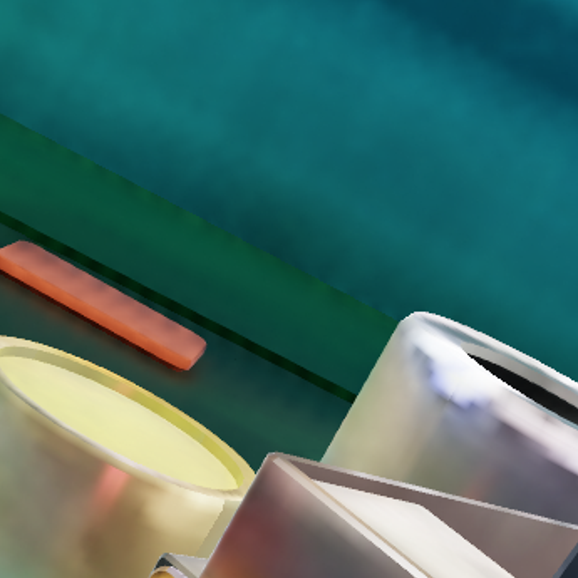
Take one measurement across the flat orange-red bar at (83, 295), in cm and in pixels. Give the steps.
Physical size ≈ 11.5 cm
Endpoints: (0, 249), (197, 359)
Apparent size = √((197 - 0)² + (359 - 249)²) = 226 px
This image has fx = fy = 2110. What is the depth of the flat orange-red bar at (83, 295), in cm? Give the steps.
Depth = focal length · physical size / apparent size = 2110 · 11.5 / 226 = 107.4 cm
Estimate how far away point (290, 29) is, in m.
1.514
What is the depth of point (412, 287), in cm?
156.6
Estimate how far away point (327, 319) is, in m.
1.416
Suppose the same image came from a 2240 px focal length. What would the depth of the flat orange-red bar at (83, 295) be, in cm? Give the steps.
Depth = focal length · physical size / apparent size = 2240 · 11.5 / 226 = 114.0 cm
